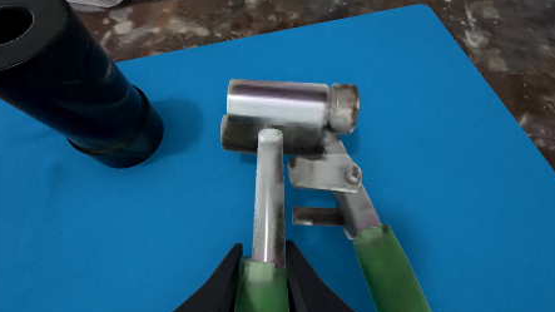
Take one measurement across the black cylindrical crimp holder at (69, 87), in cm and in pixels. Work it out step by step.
Real size ≈ 3.9 cm
Edge pixels: (31, 116), (87, 27)
Size in the image = √((87 - 31)² + (116 - 27)²) = 105 px
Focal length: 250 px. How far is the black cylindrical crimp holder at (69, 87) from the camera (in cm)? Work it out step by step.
Depth = focal length · real size / size in the image = 250 · 3.9 / 105 = 9.3 cm
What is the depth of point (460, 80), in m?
0.170
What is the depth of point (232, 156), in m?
0.146
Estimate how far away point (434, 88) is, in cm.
16.7
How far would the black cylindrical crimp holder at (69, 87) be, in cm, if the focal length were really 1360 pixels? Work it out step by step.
Depth = focal length · real size / size in the image = 1360 · 3.9 / 105 = 50.5 cm
